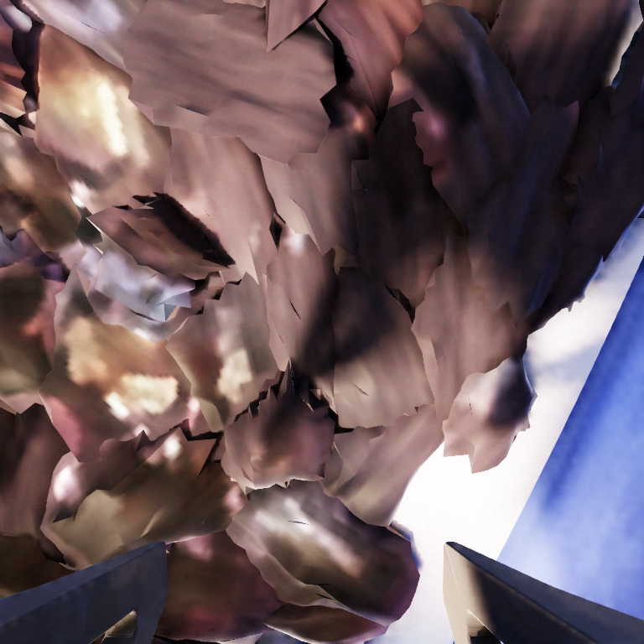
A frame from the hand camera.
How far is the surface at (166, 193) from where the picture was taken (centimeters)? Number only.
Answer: 13.5
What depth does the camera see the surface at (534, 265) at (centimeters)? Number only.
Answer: 12.7
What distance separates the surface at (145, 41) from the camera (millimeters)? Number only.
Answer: 123
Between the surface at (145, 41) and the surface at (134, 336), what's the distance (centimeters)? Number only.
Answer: 9.7
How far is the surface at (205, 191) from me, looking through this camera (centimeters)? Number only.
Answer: 13.5
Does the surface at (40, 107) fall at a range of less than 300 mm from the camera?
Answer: Yes
